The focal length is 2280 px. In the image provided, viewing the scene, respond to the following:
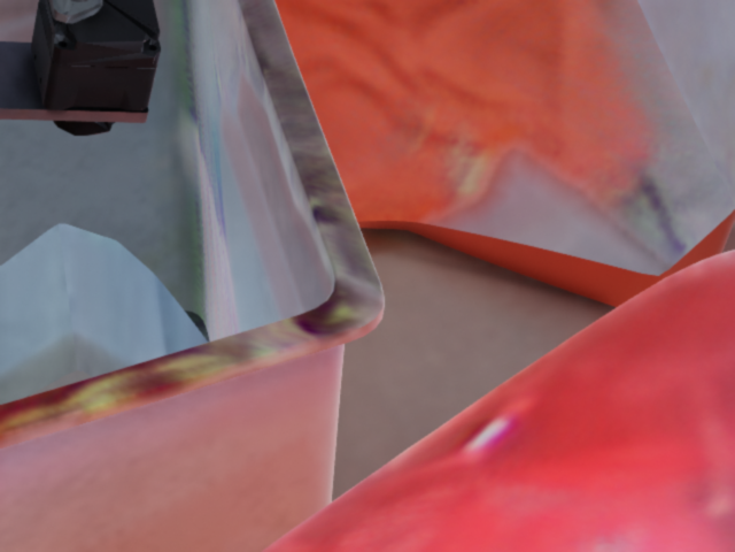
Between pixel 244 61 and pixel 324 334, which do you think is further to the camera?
pixel 244 61

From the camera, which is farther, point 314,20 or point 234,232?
point 314,20

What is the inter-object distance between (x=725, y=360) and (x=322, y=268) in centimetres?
11.5

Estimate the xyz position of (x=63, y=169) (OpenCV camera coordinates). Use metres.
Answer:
(-0.102, -0.036, 0.763)

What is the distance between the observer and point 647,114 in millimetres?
840

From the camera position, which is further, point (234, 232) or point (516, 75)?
point (516, 75)

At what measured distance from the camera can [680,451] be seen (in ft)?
1.614

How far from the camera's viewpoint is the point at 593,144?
84.0cm

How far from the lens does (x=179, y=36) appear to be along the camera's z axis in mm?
737

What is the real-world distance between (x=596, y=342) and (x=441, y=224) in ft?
1.044

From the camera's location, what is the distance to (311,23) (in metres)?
0.867

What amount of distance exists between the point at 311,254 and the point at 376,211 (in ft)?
0.878

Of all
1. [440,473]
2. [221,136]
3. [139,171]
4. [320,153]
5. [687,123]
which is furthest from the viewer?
[687,123]

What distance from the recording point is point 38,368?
667 millimetres

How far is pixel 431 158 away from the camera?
33.70 inches

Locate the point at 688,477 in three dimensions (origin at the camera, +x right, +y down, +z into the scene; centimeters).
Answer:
(6.8, 4.3, 48.4)

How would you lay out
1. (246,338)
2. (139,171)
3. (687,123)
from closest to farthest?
(246,338) < (139,171) < (687,123)

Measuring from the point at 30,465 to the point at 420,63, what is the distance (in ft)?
1.140

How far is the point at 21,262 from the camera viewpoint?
0.683 metres

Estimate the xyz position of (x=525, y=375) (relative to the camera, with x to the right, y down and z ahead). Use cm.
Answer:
(3.7, 2.3, 53.2)

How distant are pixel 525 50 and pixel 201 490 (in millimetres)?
317

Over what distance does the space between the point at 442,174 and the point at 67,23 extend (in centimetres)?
34.6

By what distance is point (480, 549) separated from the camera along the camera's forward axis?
0.476m
